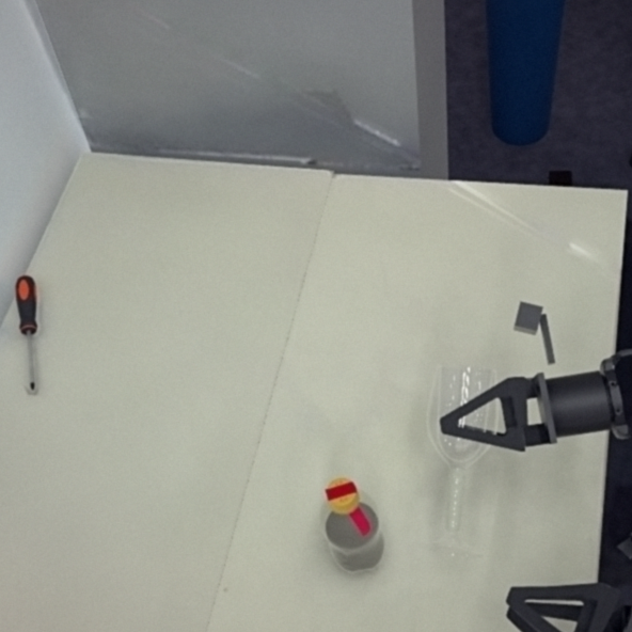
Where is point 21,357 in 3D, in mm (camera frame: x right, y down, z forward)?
(-386, 54, 1291)

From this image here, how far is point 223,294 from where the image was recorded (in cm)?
130.0

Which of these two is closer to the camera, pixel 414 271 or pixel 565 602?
pixel 565 602

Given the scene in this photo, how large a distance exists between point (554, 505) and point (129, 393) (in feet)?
1.736

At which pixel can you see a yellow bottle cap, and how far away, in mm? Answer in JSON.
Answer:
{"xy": [337, 499], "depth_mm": 948}

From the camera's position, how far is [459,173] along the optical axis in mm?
2346

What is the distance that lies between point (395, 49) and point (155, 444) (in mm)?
597

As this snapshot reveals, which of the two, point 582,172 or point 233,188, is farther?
point 582,172

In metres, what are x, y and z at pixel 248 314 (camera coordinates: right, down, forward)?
(-0.088, -0.002, 1.276)

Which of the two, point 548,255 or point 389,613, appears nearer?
point 389,613

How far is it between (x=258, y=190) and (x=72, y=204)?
0.279 m

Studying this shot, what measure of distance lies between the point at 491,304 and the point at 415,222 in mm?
167

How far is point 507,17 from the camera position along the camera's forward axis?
204.0 cm

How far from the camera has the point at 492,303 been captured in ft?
4.039

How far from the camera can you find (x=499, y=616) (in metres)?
1.018

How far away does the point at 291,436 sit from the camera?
1.167 metres

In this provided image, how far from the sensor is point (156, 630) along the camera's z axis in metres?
1.060

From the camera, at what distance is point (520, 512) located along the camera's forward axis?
3.528 feet

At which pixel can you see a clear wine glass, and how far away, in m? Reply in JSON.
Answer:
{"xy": [448, 392], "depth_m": 0.936}
